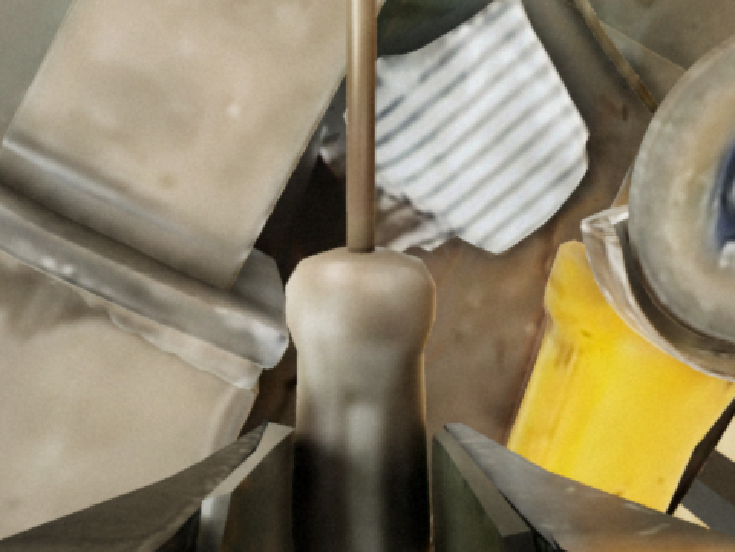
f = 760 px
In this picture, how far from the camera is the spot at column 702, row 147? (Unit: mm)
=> 218 mm
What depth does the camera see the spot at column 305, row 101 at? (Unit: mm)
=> 180 mm
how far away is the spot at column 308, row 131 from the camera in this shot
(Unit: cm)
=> 18.1 cm
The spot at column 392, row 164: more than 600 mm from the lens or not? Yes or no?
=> No
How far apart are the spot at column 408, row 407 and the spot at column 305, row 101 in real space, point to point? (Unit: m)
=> 0.099 m
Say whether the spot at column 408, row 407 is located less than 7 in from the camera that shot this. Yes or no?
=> Yes
